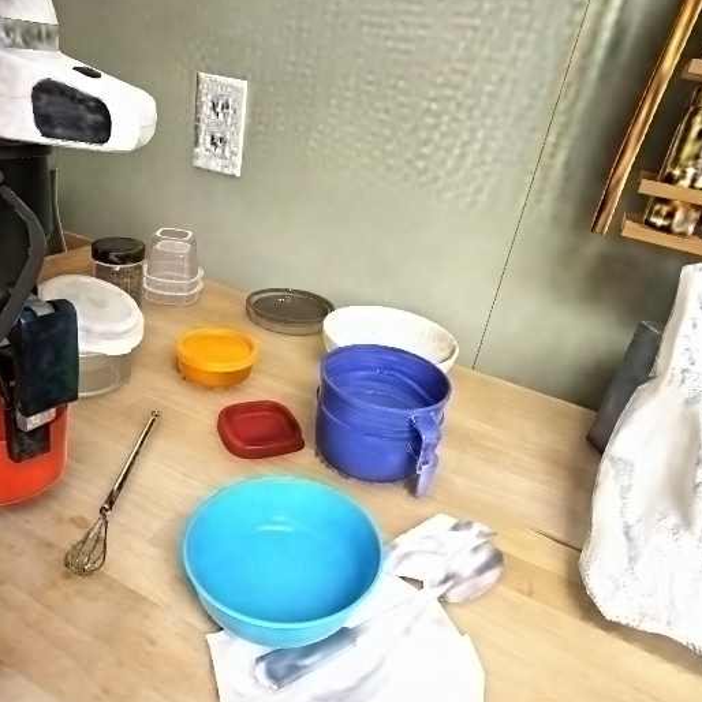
From the look of it, the dark blue cup @ [403, 388] is 51.9 cm from the camera.
Seen from the camera, the small grey dish @ [301, 316] lies at a depth of 71.3 cm.
The distance between the lens and the clear plastic containers @ [185, 273] is 68.5 cm.
Of the two, the spice rack jar @ [701, 126] and the round orange container @ [216, 358], the one nearest the camera is the spice rack jar.
